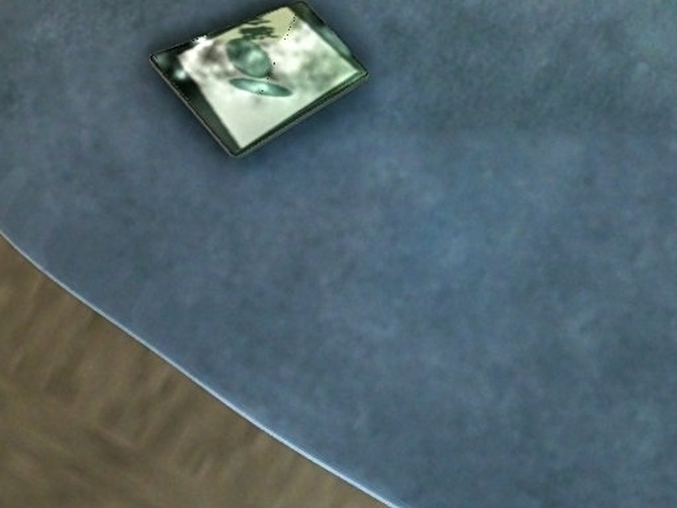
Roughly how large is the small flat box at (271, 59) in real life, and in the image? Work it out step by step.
Actual size ≈ 4.9 cm
Opposite edges: (190, 110), (327, 25)
Size in pixels = √((327 − 190)² + (110 − 25)²) = 161 px
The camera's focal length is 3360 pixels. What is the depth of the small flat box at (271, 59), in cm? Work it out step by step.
Depth = focal length × actual size ÷ size in pixels = 3360 × 4.9 ÷ 161 = 102.3 cm
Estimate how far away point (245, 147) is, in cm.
100.3
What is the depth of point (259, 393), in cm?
100.5
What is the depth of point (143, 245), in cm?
101.1
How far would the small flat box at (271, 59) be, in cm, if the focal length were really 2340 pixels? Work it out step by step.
Depth = focal length × actual size ÷ size in pixels = 2340 × 4.9 ÷ 161 = 71.2 cm
